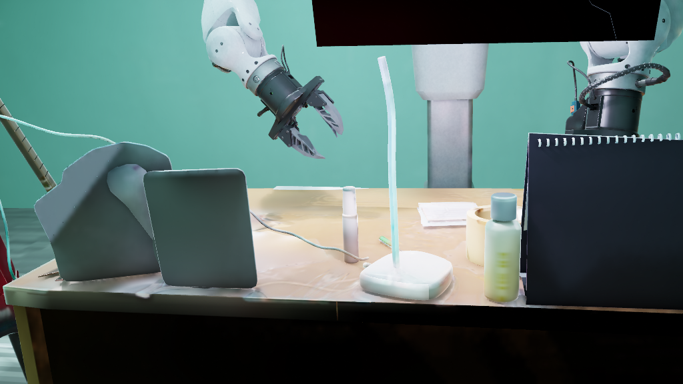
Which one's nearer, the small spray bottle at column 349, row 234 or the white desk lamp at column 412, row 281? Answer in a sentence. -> In the depth comparison of the small spray bottle at column 349, row 234 and the white desk lamp at column 412, row 281, the closer one is the white desk lamp.
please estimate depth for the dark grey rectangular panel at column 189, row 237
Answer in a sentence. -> The distance from the camera to the dark grey rectangular panel at column 189, row 237 is 73.2cm.
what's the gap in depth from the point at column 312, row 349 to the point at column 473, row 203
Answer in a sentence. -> The extra depth of the point at column 473, row 203 over the point at column 312, row 349 is 30.8cm.
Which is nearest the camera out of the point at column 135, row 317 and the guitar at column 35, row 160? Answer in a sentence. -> In this photo, of the point at column 135, row 317 and the guitar at column 35, row 160, the one closer to the camera is the point at column 135, row 317.
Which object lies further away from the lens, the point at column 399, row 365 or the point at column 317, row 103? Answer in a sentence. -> In this photo, of the point at column 399, row 365 and the point at column 317, row 103, the more distant one is the point at column 317, row 103.
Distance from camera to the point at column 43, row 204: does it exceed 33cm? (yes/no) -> yes
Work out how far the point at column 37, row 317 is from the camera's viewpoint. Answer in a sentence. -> The image puts the point at column 37, row 317 at a depth of 82.1cm.
